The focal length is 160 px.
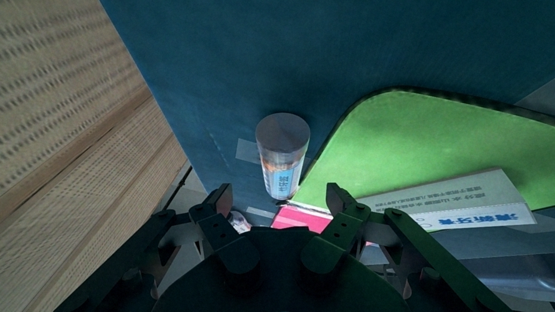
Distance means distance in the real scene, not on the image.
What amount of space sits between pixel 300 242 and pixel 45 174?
0.628 m

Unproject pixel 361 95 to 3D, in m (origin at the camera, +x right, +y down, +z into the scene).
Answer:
(0.075, -0.053, 0.144)

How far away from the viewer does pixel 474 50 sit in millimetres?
106

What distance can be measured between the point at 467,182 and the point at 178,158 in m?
1.528

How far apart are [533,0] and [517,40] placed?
0.020 metres

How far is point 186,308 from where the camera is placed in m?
0.050

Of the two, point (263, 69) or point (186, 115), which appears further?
point (186, 115)

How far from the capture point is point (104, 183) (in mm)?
619

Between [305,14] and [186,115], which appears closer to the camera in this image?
[305,14]

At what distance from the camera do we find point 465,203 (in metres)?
0.175

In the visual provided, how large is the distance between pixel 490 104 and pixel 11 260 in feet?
3.020

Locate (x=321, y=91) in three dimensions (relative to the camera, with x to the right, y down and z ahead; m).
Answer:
(0.040, -0.059, 0.148)

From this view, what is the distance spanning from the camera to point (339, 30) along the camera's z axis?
0.112m

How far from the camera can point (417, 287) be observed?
6.1cm

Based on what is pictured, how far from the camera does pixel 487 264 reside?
501 mm

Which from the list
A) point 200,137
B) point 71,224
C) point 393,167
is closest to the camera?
point 393,167

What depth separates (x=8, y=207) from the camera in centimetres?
33.5
